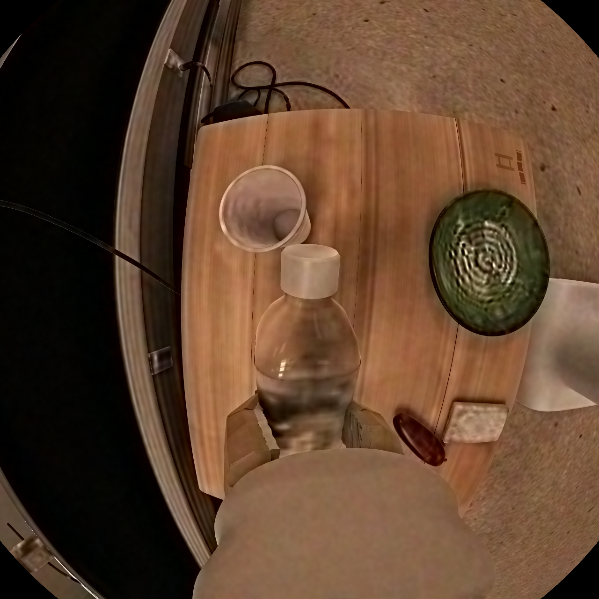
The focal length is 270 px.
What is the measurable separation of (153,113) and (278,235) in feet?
1.537

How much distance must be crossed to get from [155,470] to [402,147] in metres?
0.930

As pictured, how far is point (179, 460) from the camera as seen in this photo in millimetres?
544

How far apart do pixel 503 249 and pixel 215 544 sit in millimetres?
1121

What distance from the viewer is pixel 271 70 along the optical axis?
797mm

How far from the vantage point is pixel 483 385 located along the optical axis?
33.6 cm

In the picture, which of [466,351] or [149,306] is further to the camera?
[149,306]

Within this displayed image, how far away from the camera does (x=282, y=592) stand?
29 mm

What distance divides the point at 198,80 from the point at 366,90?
2.257ft

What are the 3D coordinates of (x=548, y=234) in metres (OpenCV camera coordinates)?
(0.885, -0.231, 0.627)

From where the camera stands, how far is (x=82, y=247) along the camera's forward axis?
45.3 centimetres

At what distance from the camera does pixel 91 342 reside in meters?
0.480

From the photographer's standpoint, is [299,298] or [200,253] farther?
[200,253]

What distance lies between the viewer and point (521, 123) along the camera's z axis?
1.957ft

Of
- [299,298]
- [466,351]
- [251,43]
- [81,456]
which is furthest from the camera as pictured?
[251,43]

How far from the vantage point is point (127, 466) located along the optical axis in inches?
20.31

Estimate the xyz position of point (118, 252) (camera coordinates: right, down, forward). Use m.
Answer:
(-0.348, -0.091, 0.423)
